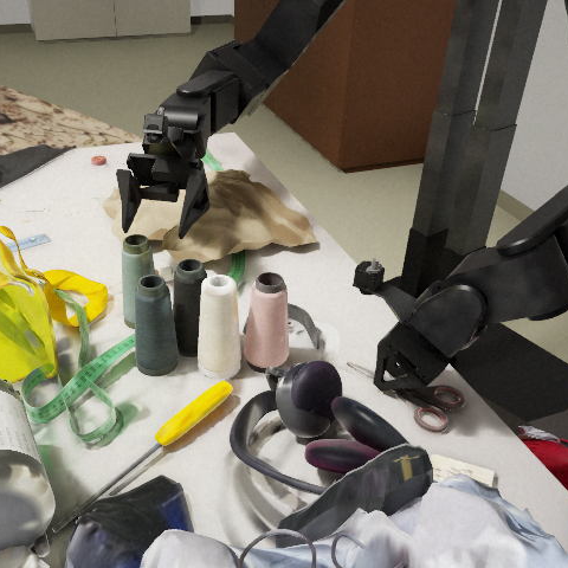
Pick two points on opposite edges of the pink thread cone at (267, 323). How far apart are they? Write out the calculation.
Actual span ≈ 4.8 cm
Endpoints: (247, 323), (288, 323)
Apparent span = 288 - 247 = 41 px
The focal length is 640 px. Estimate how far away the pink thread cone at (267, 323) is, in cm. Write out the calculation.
Depth = focal length * actual span / apparent span = 640 * 4.8 / 41 = 74.9 cm
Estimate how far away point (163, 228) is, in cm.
97.4
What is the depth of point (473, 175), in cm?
123.1
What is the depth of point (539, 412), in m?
1.440
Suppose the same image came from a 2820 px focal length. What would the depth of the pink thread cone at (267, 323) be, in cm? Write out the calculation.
Depth = focal length * actual span / apparent span = 2820 * 4.8 / 41 = 330.1 cm
